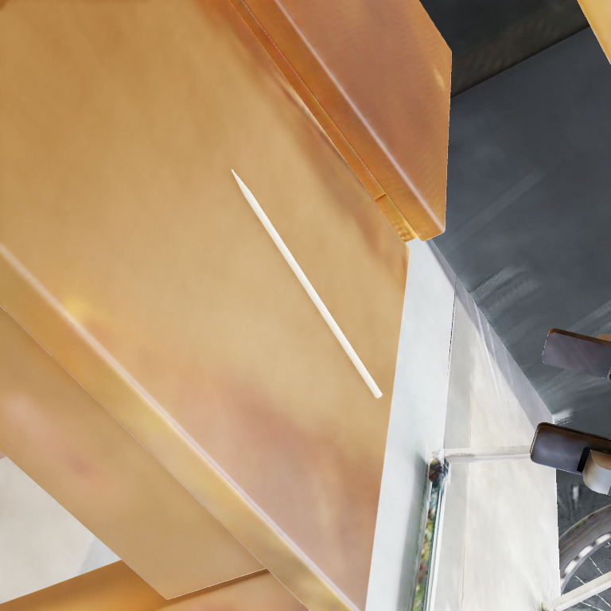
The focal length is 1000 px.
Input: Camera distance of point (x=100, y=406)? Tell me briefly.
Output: Approximately 0.404 meters.
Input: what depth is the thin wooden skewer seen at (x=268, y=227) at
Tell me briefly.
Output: Roughly 0.521 meters.
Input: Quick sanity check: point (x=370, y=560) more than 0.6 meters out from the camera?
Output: Nope.
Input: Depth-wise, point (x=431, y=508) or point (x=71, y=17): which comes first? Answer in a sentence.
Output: It looks like point (x=71, y=17) is nearer.
